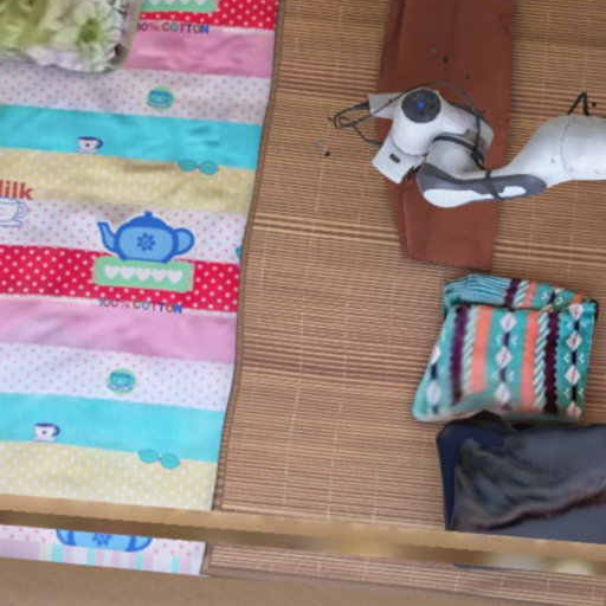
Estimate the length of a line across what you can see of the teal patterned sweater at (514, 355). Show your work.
Physical size ≈ 29.5 cm
Opposite edges: (434, 345), (589, 366)
Size in the image = √((589 − 434)² + (366 − 345)²) = 156 px
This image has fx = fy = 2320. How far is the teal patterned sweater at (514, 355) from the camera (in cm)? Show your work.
Distance = focal length × physical size / size in the image = 2320 × 29.5 / 156 = 438.7 cm
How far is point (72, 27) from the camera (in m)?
4.534
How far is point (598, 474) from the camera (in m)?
4.207
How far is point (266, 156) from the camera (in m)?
4.513
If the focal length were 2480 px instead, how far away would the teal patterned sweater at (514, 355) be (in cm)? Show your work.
Distance = focal length × physical size / size in the image = 2480 × 29.5 / 156 = 469.0 cm
